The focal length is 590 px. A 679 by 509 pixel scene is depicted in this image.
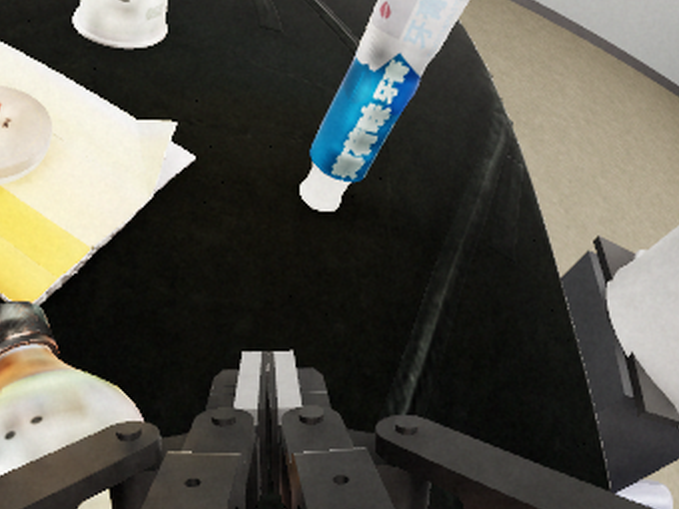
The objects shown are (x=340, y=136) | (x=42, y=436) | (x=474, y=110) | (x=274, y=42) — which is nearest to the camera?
(x=42, y=436)

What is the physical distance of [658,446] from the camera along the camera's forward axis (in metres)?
0.43

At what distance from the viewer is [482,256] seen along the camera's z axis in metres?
0.40

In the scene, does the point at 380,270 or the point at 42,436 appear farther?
the point at 380,270

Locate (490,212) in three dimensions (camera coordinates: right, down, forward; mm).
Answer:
(114, -32, 440)

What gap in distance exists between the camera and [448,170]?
1.487 ft

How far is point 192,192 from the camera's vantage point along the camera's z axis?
1.084ft

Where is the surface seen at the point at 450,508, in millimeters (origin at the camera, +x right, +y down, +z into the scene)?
(55, 121, 266)

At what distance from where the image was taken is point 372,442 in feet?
0.38

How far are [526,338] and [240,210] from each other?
19.5cm

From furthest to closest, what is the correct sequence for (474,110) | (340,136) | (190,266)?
(474,110), (340,136), (190,266)

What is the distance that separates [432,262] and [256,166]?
0.13 meters

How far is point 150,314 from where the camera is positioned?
0.27 meters

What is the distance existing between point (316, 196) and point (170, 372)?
14.8cm

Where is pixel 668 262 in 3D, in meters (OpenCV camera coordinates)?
(0.243, 0.003, 0.394)

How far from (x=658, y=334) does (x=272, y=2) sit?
43.9 cm

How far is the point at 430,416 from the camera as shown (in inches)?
11.68

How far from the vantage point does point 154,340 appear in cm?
26.1

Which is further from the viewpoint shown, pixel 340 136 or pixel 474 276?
pixel 474 276

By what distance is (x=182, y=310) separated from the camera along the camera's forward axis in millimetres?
278

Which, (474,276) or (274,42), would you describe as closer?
(474,276)

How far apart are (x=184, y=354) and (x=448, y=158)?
284mm

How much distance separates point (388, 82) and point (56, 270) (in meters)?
0.19
